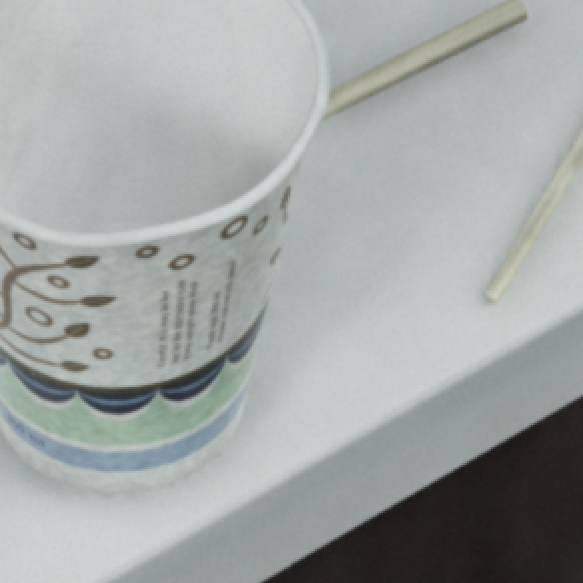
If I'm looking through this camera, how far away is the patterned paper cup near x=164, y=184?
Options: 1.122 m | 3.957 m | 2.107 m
1.122 m
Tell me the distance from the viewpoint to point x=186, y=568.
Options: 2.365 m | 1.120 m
1.120 m
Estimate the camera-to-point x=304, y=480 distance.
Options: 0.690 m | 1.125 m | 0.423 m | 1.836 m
1.125 m
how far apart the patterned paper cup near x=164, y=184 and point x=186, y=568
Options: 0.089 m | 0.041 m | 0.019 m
0.089 m
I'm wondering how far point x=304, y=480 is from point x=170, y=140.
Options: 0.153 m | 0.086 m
0.086 m
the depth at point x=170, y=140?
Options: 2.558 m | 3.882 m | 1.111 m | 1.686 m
1.111 m
